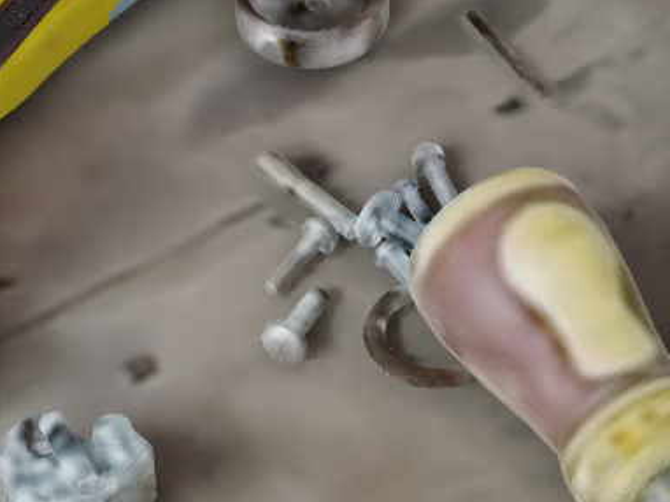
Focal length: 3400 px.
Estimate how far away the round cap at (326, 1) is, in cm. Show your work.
Physical span ≈ 2.7 cm
Edge pixels: (235, 1), (388, 1)
Apparent span = 388 − 235 = 153 px
Depth = focal length × physical span / apparent span = 3400 × 2.7 / 153 = 60.0 cm
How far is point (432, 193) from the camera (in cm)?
58.0
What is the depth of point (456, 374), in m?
0.548
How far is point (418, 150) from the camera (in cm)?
57.9
